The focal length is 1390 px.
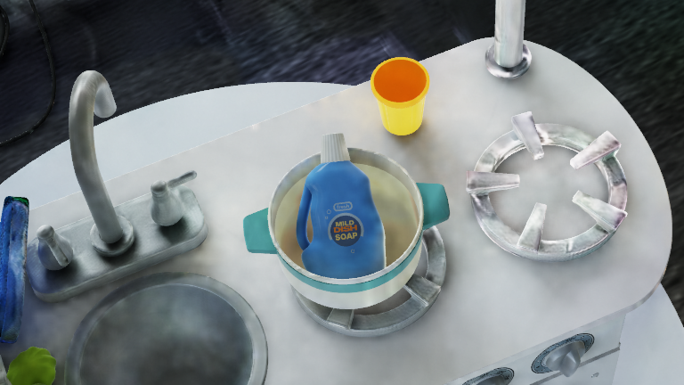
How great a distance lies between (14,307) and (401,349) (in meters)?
0.311

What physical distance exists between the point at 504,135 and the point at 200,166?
0.269 meters

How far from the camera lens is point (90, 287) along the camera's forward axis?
117.4 cm

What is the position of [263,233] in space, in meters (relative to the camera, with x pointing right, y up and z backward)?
(-0.062, -0.033, -1.101)

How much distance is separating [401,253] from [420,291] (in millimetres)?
38

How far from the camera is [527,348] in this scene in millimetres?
1123

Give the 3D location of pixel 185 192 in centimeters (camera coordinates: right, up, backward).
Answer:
(-13.5, 0.0, -120.3)

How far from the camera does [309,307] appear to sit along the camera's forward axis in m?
1.142

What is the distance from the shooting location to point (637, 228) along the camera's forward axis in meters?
1.174

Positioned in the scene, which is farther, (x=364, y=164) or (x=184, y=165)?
(x=184, y=165)

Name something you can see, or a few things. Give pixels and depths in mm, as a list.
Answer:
- blue bottle (343, 251): 1101 mm
- yellow cup (410, 80): 1228 mm
- black cable (52, 102): 2759 mm

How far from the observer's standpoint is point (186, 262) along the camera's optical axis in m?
1.185

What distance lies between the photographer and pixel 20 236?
1.139m

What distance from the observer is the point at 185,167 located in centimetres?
123.6

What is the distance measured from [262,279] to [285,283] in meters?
0.020

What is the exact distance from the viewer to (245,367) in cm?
116.7

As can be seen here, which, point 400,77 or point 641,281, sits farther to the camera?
point 400,77
